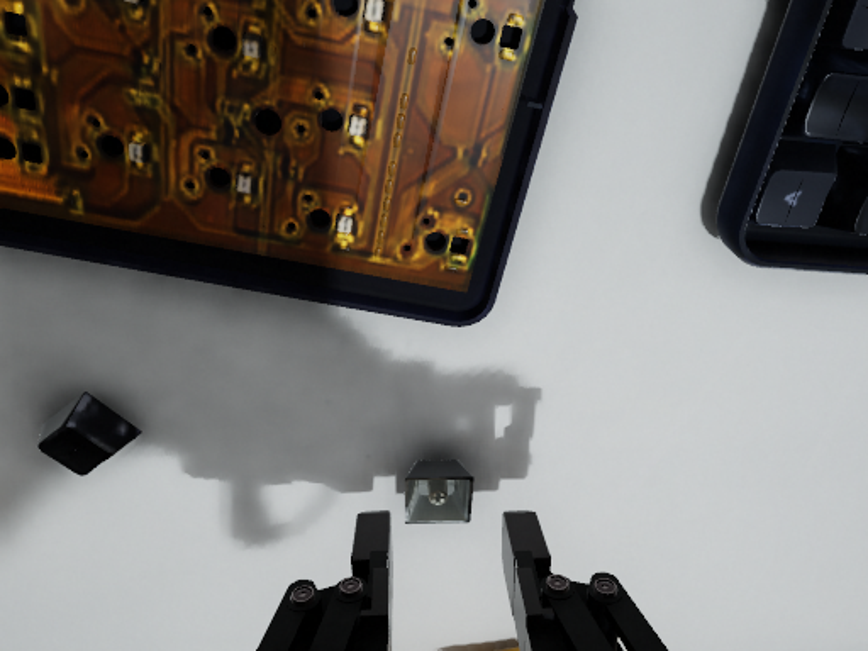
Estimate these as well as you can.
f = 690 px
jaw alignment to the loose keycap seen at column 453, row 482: 3 millimetres to the right, 2 millimetres up
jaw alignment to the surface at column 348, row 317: 23 millimetres to the left, 55 millimetres up
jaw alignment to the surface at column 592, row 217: 32 millimetres to the right, 80 millimetres up
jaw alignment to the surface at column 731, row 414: 79 millimetres to the right, 23 millimetres up
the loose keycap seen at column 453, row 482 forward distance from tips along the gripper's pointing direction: 20 millimetres
